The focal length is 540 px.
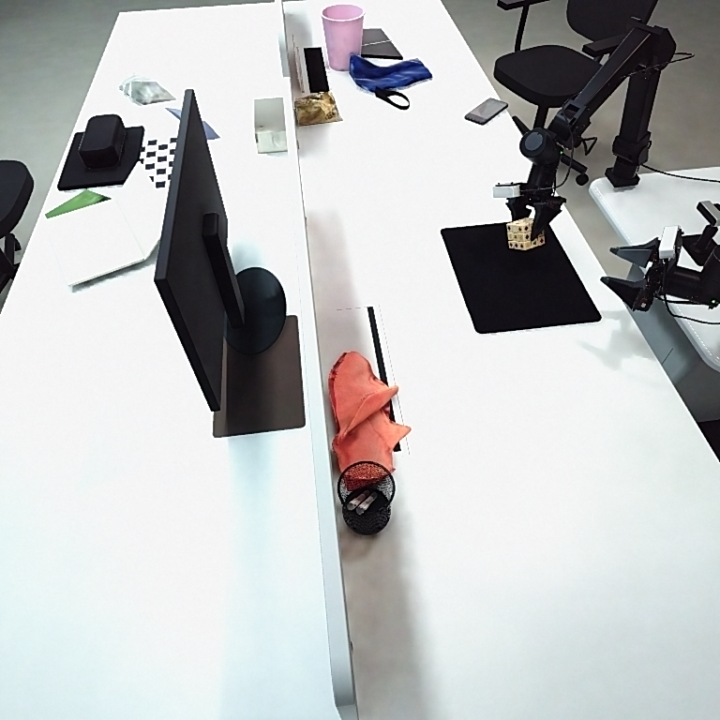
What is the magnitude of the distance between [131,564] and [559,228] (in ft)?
3.992

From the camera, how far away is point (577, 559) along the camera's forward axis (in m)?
0.860

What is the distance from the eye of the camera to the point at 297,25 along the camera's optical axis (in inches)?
87.36

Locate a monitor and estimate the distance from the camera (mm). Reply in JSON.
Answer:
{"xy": [195, 305], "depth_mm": 868}

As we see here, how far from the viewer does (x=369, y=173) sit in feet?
5.060

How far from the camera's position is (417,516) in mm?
908

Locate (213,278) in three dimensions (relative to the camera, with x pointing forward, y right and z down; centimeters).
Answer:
(104.0, -28.5, -15.7)

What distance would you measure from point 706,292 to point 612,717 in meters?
0.719

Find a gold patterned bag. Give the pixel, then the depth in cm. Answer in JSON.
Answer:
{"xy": [322, 105], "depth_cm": 168.6}

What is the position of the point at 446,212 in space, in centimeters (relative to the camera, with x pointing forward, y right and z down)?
(142.5, 23.0, -39.2)

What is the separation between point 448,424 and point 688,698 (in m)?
0.528

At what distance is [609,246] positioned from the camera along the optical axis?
8.093 ft

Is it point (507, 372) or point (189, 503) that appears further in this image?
point (507, 372)

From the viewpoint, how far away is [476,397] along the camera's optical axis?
3.463 feet

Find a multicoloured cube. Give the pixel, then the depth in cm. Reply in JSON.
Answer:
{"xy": [520, 230], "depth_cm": 119.4}

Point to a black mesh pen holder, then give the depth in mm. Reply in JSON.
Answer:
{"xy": [367, 527], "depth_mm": 895}

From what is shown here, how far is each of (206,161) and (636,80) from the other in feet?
3.229

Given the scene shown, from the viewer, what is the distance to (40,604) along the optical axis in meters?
0.831

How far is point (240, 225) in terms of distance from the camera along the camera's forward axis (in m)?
1.405

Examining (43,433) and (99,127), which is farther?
(99,127)

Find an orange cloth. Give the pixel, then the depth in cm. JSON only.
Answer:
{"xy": [367, 428], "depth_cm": 100.2}
